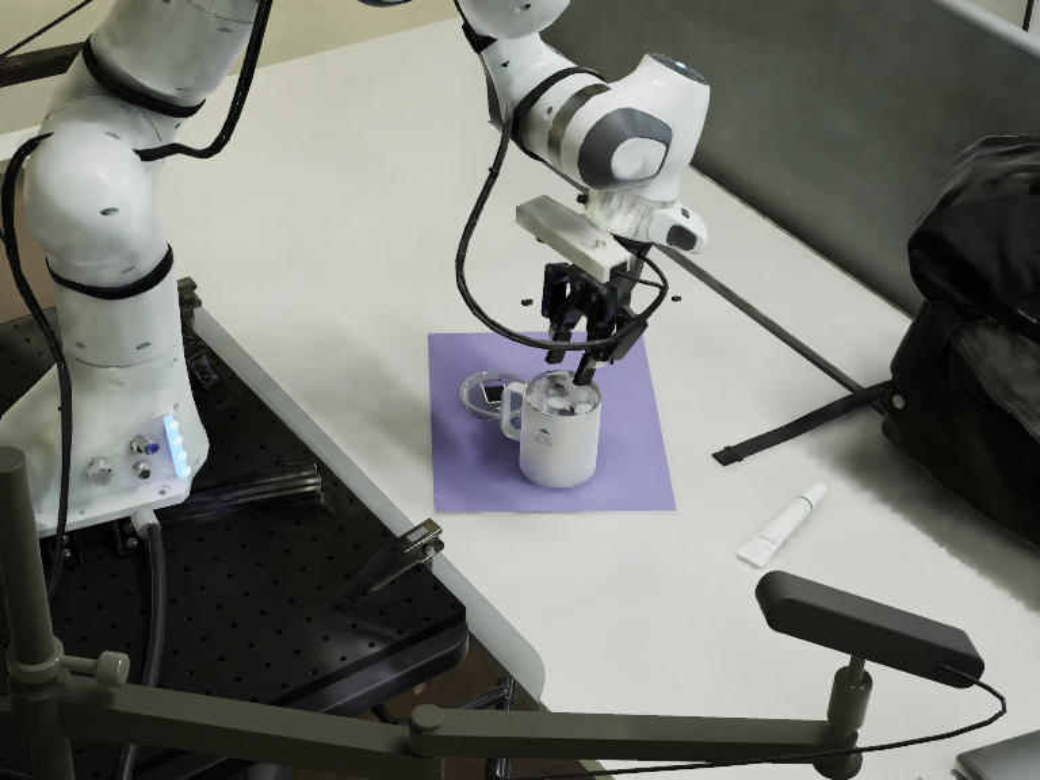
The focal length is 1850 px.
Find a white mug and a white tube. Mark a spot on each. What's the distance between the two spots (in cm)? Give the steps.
White mug: pixel (553, 461), depth ≈ 199.4 cm
White tube: pixel (790, 519), depth ≈ 196.9 cm
Offset across the image ≈ 25.8 cm
Depth offset = 199.4 - 196.9 = 2.5 cm
Straight-line distance = √(offset across the image² + depth offset²) = √(25.8² + 2.5²) = 25.9 cm
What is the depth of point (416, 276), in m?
2.341
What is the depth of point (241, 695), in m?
1.610
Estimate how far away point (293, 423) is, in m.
2.100
